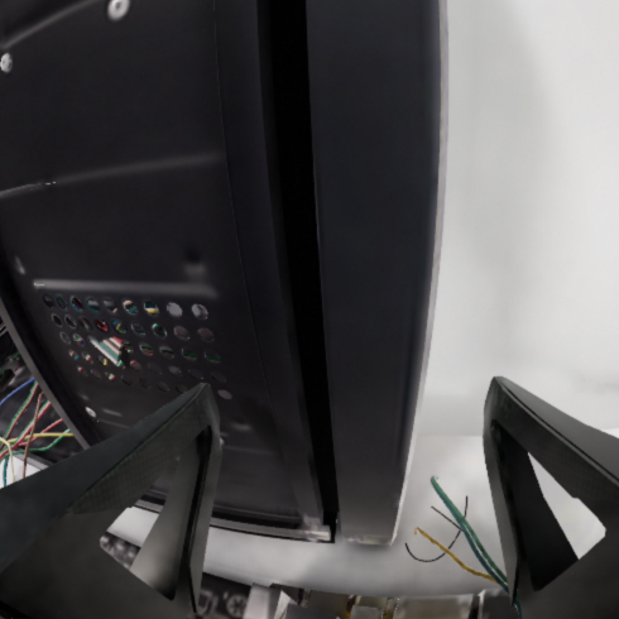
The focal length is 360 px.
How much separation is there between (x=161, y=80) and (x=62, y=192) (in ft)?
0.15

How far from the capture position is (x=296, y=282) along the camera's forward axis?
0.320 feet

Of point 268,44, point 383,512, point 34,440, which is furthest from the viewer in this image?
point 34,440

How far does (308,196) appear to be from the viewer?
8.3 centimetres

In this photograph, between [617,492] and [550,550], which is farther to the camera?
[550,550]

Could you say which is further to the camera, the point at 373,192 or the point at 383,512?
the point at 383,512

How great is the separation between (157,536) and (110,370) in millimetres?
66

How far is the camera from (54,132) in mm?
72

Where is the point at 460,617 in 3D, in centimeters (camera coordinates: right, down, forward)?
(6.1, 13.8, 10.9)

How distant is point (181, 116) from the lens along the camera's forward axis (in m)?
0.07

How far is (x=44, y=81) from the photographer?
64 millimetres

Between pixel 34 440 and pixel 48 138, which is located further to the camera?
pixel 34 440

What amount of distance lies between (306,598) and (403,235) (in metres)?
0.17

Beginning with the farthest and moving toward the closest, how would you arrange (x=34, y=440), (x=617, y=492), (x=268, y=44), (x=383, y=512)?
1. (x=34, y=440)
2. (x=383, y=512)
3. (x=268, y=44)
4. (x=617, y=492)

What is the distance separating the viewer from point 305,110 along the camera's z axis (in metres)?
0.07

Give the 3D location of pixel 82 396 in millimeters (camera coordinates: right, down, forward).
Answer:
(-100, 40, 137)

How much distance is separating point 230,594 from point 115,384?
11.7 centimetres

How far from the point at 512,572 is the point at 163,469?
86 millimetres

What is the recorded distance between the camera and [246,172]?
2.71 inches

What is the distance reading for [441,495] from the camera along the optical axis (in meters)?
0.13

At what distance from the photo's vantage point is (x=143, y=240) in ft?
0.28

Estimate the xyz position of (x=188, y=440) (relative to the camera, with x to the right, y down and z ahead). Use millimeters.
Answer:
(-29, 32, 81)

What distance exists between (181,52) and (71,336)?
104 millimetres
